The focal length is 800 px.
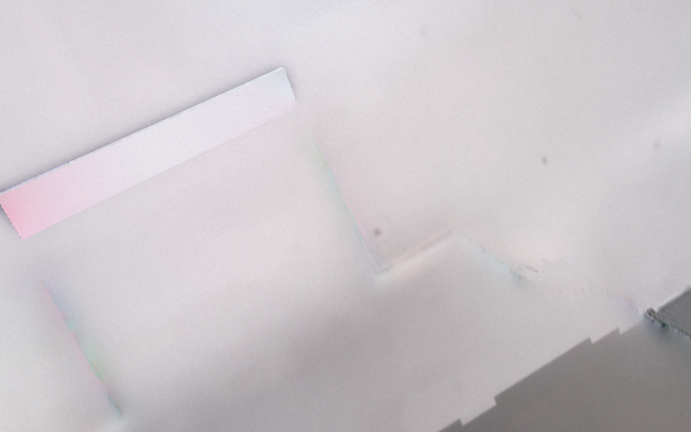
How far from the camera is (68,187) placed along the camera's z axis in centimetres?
63.0

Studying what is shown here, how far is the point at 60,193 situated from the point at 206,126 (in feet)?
0.419

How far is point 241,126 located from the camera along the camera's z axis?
676mm

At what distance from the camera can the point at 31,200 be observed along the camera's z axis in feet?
2.036

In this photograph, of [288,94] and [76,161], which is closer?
[76,161]

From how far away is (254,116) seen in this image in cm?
67.8

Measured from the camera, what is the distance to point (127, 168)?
2.116 ft

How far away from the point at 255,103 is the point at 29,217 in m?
0.203

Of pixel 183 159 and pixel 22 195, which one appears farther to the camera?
pixel 183 159

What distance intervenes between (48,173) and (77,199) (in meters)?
0.031

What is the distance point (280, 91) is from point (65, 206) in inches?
7.87

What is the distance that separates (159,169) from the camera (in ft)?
2.155

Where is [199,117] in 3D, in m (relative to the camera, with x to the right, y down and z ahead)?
(-0.121, -0.081, 0.657)

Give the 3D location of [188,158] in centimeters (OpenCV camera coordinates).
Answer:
(-13.1, -4.8, 66.5)

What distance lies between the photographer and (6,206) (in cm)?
61.4

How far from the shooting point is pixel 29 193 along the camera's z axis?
2.028ft

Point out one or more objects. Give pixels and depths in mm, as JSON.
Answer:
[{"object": "rectangular board", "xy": [101, 176], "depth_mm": 638}]
